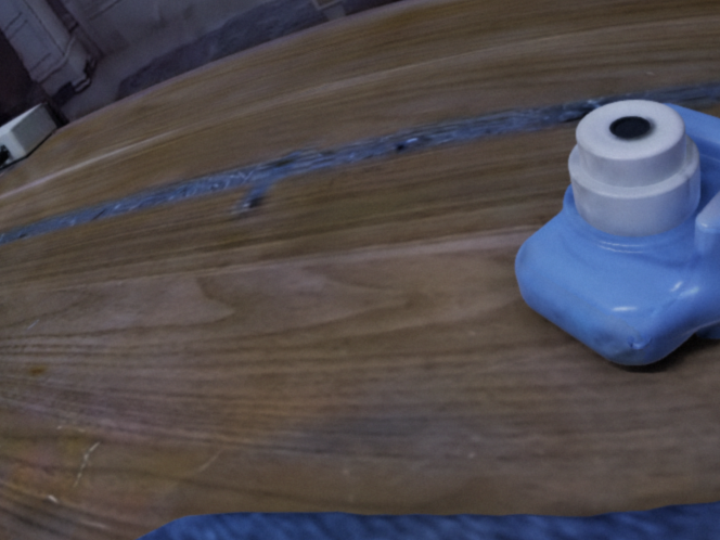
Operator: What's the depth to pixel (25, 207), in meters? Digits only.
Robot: 0.465
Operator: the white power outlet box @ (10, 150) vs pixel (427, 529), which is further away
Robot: white power outlet box @ (10, 150)
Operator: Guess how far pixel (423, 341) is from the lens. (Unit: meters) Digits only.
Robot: 0.164
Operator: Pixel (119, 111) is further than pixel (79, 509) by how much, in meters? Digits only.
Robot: 0.416
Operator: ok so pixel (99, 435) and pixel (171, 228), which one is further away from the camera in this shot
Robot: pixel (171, 228)
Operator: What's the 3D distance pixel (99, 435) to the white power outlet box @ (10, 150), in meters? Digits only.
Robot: 0.635
